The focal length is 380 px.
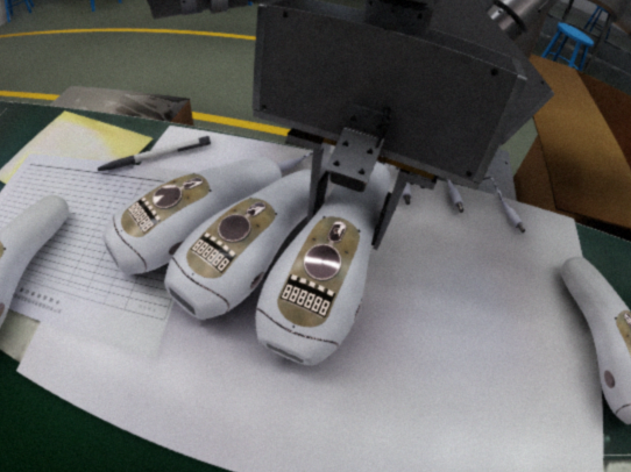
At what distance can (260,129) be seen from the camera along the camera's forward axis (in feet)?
5.311

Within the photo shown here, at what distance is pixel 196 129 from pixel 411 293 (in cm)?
33.2

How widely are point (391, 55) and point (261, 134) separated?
57.91 inches

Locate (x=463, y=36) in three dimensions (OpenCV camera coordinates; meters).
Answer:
(0.130, -0.175, 0.284)

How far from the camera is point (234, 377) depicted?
0.941 ft

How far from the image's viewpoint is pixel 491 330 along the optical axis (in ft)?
1.070

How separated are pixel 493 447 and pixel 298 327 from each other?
0.196m

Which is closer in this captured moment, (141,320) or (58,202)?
(141,320)

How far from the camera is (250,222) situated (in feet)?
1.012

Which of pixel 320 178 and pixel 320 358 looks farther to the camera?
pixel 320 178

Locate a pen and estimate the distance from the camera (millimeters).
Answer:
(113, 165), 402 millimeters

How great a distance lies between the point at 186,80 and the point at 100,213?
5.714 feet

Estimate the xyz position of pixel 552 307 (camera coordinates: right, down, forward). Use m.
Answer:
(0.251, 0.076, 0.344)

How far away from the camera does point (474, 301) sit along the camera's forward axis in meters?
0.344

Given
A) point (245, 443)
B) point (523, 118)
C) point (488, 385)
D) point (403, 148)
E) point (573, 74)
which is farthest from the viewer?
point (573, 74)

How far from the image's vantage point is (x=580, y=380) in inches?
11.62

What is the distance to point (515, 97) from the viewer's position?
18.4 cm

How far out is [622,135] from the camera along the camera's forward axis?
78.5 centimetres
